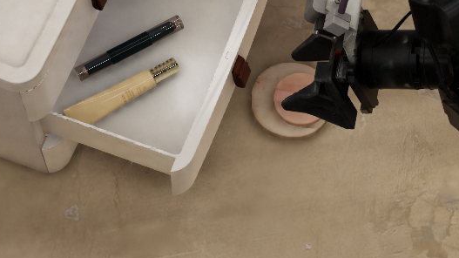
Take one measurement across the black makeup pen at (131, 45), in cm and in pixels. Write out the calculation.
Physical size ≈ 4.6 cm
Endpoints: (110, 57), (149, 37)
Size in the image = √((149 - 110)² + (57 - 37)²) = 44 px
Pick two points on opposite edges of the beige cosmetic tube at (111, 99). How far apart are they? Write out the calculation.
Physical size ≈ 2.3 cm
Endpoints: (106, 89), (116, 109)
Size in the image = √((116 - 106)² + (109 - 89)²) = 22 px
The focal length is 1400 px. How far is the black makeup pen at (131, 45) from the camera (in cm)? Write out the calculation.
Distance = focal length × physical size / size in the image = 1400 × 4.6 / 44 = 146.4 cm
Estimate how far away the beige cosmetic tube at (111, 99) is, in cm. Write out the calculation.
Distance = focal length × physical size / size in the image = 1400 × 2.3 / 22 = 146.4 cm
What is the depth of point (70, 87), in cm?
145.9
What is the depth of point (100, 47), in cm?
147.7
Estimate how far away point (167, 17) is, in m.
1.491
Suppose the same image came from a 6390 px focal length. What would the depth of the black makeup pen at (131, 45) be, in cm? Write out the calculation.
Distance = focal length × physical size / size in the image = 6390 × 4.6 / 44 = 668.0 cm
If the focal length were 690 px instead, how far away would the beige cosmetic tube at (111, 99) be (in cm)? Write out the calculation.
Distance = focal length × physical size / size in the image = 690 × 2.3 / 22 = 72.1 cm
